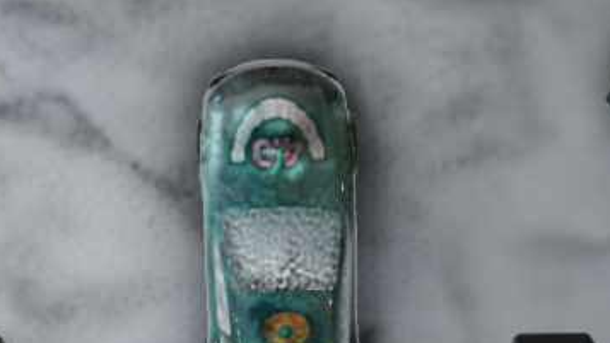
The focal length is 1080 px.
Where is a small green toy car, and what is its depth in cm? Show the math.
Pixel: (263, 290)
Edge pixels: (205, 264), (356, 260)
Span in pixels = √((356 - 205)² + (264 - 260)²) = 151 px
True span ≈ 2.5 cm
Distance from the camera = focal length · true span / span in pixels = 1080 · 2.5 / 151 = 17.9 cm
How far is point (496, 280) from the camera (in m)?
0.20
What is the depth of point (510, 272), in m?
0.20
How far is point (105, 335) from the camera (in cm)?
19.1
